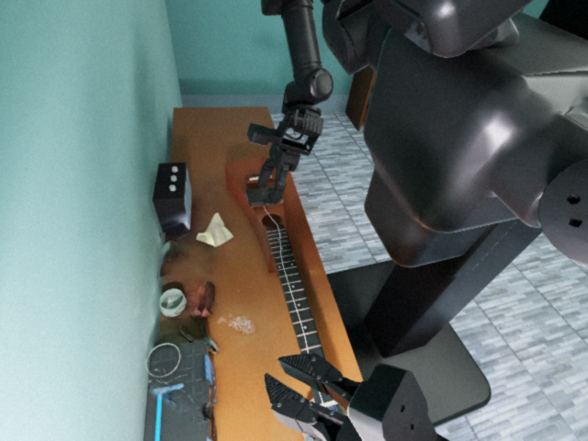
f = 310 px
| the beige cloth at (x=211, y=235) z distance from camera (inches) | 36.7 |
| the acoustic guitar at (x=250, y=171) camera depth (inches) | 40.3 |
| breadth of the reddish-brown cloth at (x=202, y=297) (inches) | 2.7 |
